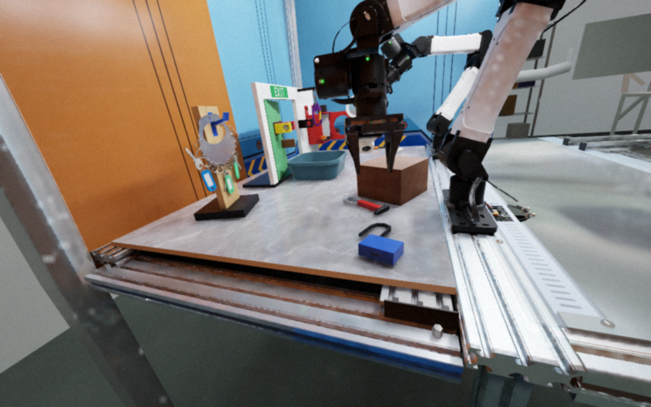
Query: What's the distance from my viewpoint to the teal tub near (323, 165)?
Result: It's roughly 78.7 centimetres from the lens.
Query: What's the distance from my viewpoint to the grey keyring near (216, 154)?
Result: It's roughly 55.5 centimetres from the lens.
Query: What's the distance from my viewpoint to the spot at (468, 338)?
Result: It's roughly 24.3 centimetres from the lens.
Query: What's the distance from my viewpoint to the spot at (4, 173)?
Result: It's roughly 40.7 centimetres from the lens.
